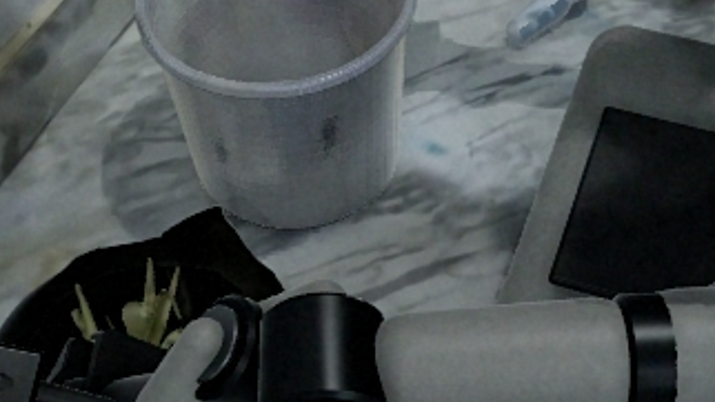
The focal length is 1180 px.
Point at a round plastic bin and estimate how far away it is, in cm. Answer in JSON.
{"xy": [311, 52], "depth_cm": 133.7}
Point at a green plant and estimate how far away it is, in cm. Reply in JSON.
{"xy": [136, 316], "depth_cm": 99.8}
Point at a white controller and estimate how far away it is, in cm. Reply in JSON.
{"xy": [527, 25], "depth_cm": 137.8}
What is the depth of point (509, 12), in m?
1.438
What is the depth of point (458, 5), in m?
1.446
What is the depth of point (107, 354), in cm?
67.9
